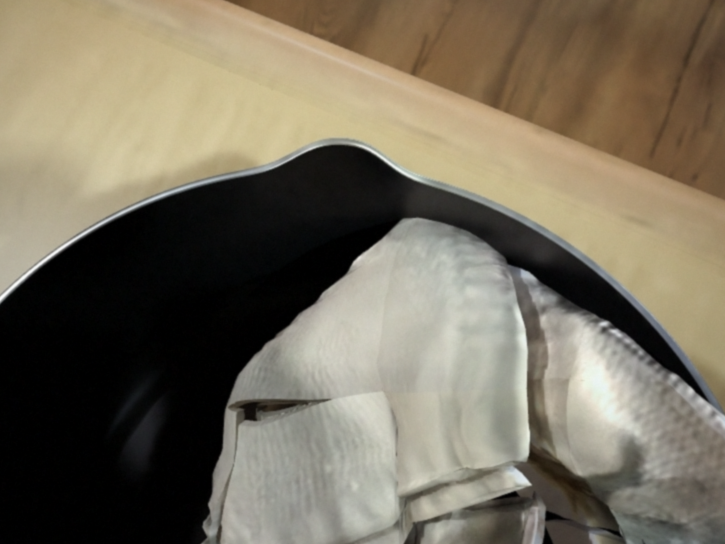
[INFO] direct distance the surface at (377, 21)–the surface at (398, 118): 0.921 meters.
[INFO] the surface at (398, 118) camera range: 0.315 meters.
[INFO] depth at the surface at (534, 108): 1.136 meters.
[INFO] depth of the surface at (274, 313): 0.298 meters.
